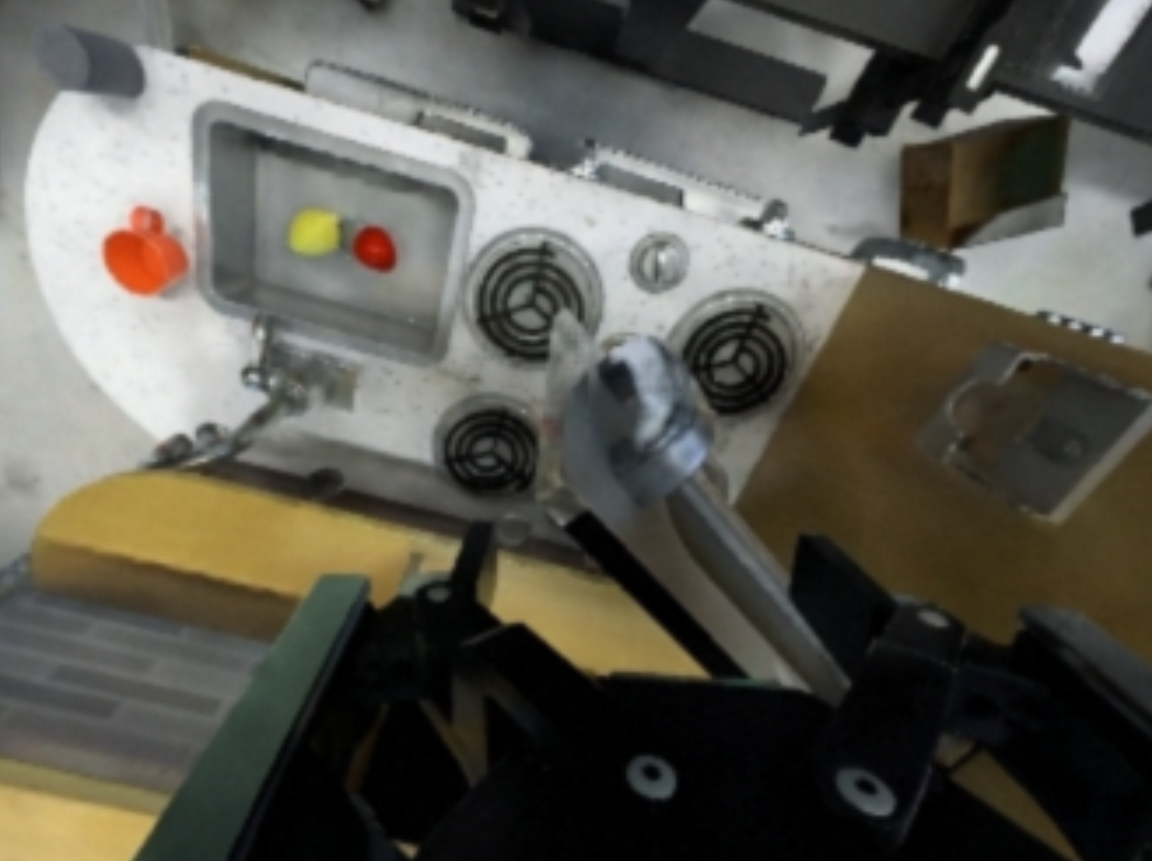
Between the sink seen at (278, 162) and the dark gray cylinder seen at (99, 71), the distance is 147 mm.
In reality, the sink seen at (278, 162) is 255 mm wide.
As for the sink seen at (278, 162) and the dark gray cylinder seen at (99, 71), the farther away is the sink.
